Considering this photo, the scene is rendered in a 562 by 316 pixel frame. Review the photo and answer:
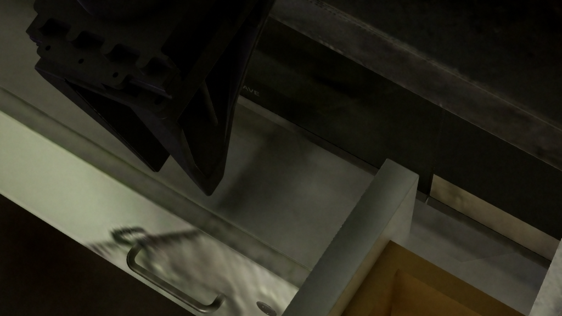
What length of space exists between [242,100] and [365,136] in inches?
5.48

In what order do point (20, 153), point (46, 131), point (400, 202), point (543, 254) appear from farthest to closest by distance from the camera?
1. point (20, 153)
2. point (46, 131)
3. point (543, 254)
4. point (400, 202)

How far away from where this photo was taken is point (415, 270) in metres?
0.67

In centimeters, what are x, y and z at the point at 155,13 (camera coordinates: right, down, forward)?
(-4.9, -5.7, 50.2)

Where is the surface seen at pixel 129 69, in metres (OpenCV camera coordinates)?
(-0.059, -0.034, 0.499)

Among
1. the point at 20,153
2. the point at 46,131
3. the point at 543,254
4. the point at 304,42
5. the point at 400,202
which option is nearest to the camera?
the point at 400,202

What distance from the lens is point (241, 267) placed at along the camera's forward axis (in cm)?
116.2

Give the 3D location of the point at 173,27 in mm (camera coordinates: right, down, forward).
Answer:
(-42, -50, 494)

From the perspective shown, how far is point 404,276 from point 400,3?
0.14 metres

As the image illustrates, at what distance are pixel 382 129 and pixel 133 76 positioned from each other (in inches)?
23.74

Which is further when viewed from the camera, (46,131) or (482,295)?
(46,131)

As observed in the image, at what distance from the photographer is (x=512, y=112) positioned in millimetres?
641

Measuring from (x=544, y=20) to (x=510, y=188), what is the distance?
1.307 ft

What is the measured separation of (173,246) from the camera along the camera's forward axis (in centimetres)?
123.0

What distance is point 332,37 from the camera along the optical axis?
685 mm

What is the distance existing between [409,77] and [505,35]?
0.06 m

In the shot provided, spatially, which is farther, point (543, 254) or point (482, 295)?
point (543, 254)

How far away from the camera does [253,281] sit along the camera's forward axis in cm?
117.6

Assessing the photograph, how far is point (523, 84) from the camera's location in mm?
641

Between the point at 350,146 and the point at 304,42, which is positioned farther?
the point at 350,146

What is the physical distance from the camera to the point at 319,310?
0.63 m

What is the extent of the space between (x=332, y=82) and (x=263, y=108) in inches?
5.23

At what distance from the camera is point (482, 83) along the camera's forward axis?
0.64m
